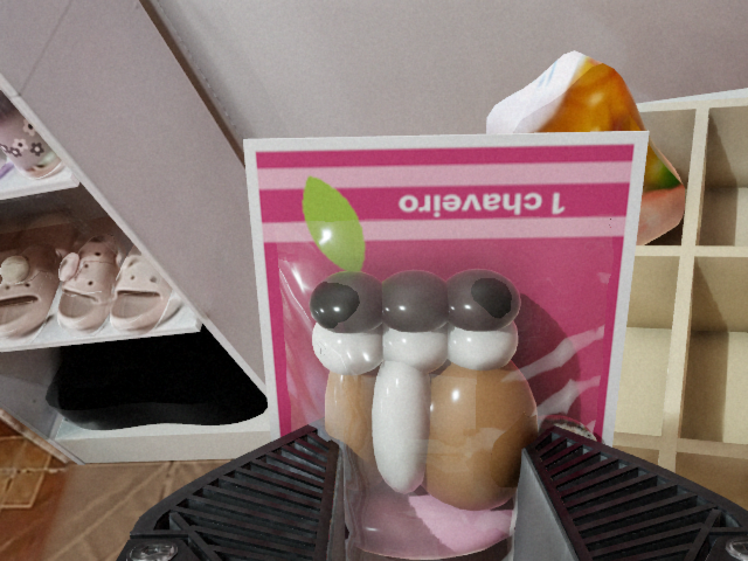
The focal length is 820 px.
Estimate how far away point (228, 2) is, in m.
1.123
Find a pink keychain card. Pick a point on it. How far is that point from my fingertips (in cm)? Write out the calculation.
Where the fingertips would meet: pixel (426, 487), depth ≈ 14.3 cm
Pink keychain card: pixel (475, 253), depth ≈ 12.7 cm
Ahead = object depth − fingertip depth = 12.7 − 14.3 = -1.6 cm
Right of the fingertips ≈ 0.7 cm
Down from the fingertips ≈ -4.0 cm
Distance = √(ahead² + right² + down²) = √((-1.6)² + 0.7² + (-4.0)²) = 4.4 cm
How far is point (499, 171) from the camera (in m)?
0.128
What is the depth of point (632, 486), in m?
0.113
